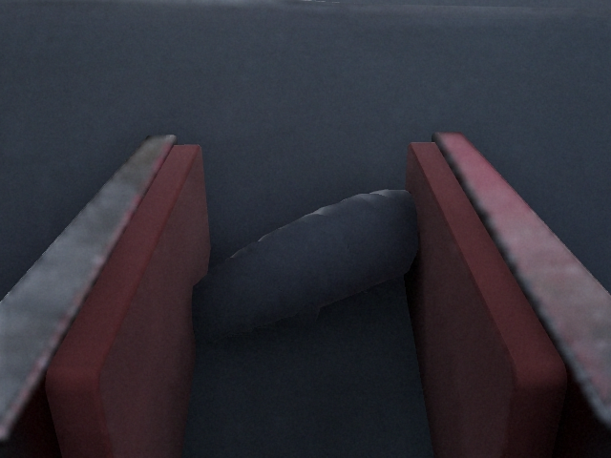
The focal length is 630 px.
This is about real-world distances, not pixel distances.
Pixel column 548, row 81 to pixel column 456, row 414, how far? 7 centimetres.
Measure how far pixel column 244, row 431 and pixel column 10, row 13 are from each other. 8 centimetres.
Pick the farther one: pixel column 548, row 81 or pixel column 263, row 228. Pixel column 548, row 81.
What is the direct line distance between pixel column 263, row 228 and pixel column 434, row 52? 5 centimetres.
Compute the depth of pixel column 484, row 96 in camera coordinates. 10 centimetres.
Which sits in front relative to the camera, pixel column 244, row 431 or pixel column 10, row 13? Pixel column 244, row 431.
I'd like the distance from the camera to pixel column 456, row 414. 5 centimetres.
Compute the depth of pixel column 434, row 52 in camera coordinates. 11 centimetres.
